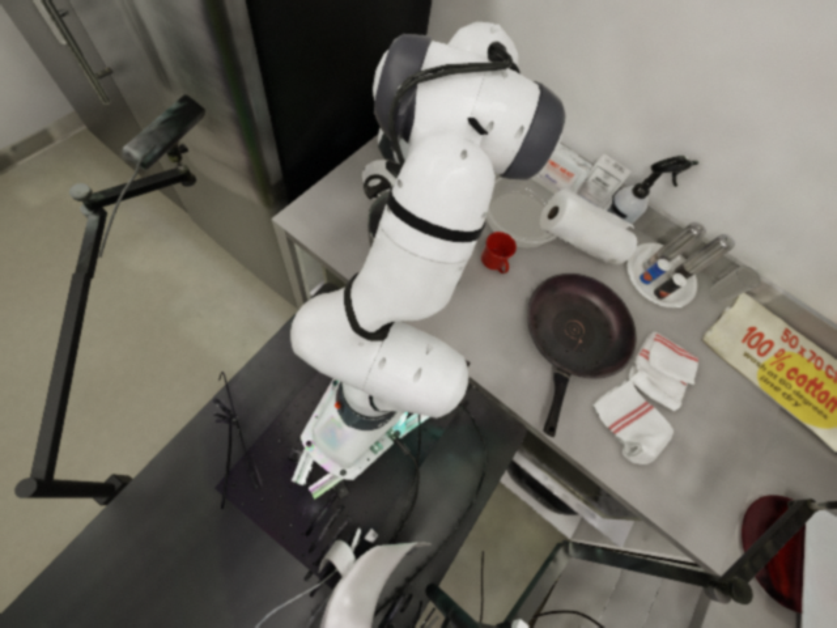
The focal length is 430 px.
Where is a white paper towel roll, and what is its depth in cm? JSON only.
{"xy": [590, 234], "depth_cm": 119.9}
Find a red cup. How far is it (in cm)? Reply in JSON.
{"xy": [497, 250], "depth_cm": 130.1}
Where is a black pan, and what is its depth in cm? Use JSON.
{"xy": [569, 315], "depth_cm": 123.9}
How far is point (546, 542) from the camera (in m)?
1.835
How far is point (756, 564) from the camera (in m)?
0.676
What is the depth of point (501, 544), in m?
1.807
